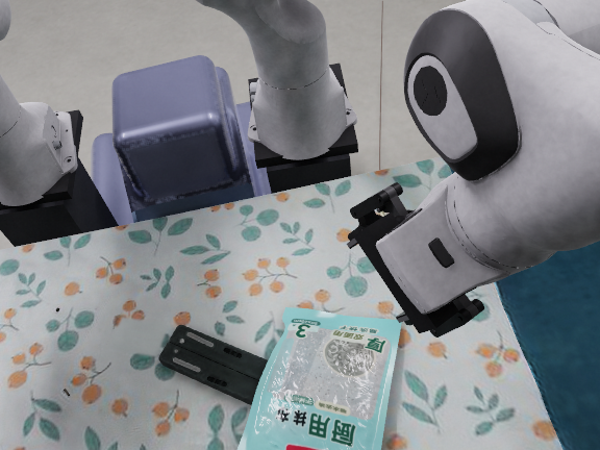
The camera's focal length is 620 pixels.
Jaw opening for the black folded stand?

6.3 cm

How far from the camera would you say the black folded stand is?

85.2 cm

